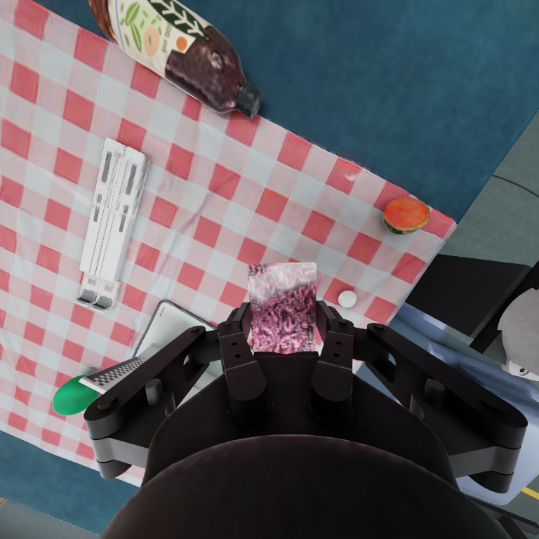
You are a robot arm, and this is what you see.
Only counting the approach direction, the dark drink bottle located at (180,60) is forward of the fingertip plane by 8.6 cm.
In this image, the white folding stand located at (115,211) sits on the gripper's left.
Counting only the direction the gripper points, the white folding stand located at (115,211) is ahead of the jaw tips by 13.4 cm.
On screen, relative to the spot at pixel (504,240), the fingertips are lower.
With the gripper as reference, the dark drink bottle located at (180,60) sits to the left.
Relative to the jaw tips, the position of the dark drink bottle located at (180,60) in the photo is higher.
